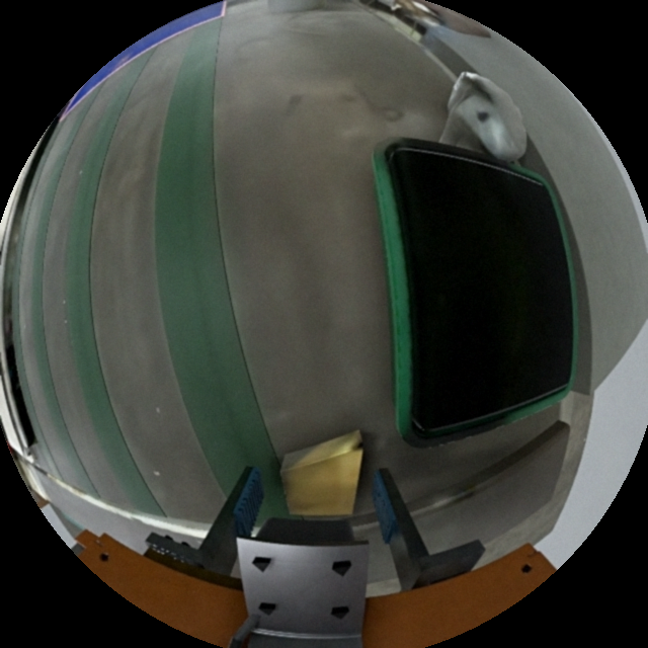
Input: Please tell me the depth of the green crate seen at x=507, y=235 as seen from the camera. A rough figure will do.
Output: The green crate seen at x=507, y=235 sits about 9 cm away.
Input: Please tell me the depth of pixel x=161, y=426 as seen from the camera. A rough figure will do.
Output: Pixel x=161, y=426 sits about 14 cm away.
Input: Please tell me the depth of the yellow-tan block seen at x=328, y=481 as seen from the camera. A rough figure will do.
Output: The yellow-tan block seen at x=328, y=481 sits about 11 cm away.
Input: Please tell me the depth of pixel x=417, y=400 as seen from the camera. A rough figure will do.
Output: Pixel x=417, y=400 sits about 10 cm away.
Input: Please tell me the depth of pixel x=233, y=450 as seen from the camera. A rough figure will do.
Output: Pixel x=233, y=450 sits about 13 cm away.
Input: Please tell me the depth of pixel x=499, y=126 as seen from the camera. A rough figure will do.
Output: Pixel x=499, y=126 sits about 9 cm away.
